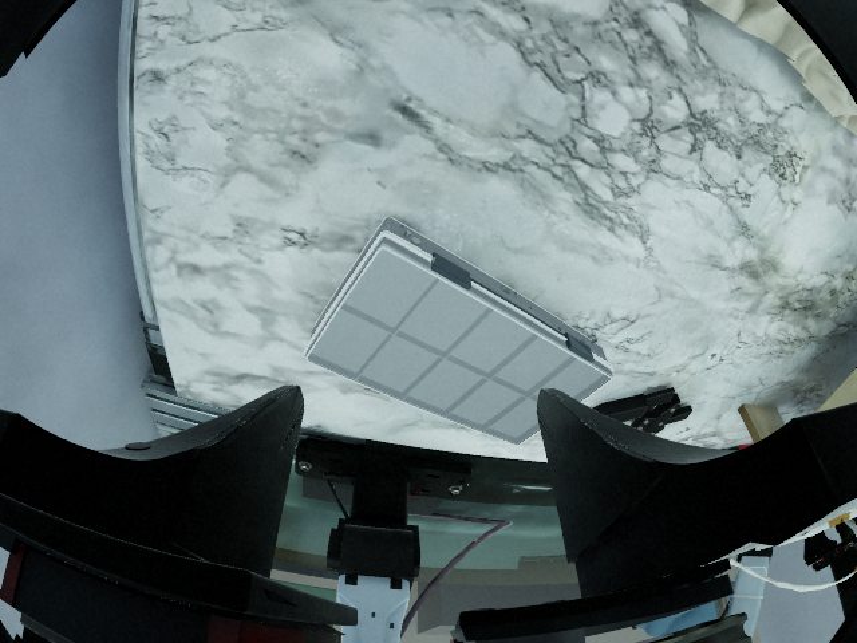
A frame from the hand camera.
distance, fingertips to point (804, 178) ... 33.5 centimeters
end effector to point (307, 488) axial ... 10.4 centimeters
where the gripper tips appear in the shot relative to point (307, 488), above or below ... above
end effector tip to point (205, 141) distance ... 20.3 centimeters
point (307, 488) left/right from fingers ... 14.9 centimeters to the left
